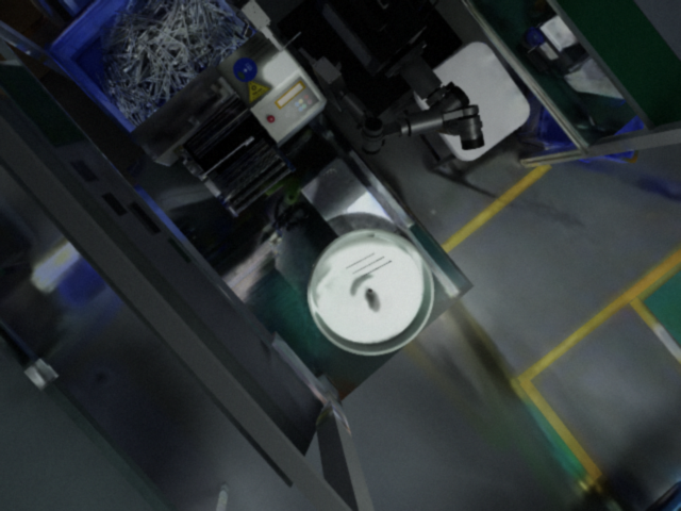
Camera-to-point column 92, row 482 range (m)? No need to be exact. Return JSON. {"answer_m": 2.6}
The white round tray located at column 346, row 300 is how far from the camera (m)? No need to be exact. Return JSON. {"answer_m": 2.6}
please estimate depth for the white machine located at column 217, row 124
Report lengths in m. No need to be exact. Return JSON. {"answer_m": 2.3}
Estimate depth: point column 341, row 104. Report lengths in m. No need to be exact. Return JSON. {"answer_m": 2.1}
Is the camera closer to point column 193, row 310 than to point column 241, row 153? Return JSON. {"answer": true}
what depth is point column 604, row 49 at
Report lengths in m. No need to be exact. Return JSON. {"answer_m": 2.1}
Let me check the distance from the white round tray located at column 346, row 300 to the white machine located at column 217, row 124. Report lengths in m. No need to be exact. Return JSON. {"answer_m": 0.7}
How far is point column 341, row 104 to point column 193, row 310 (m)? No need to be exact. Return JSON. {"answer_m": 0.7}
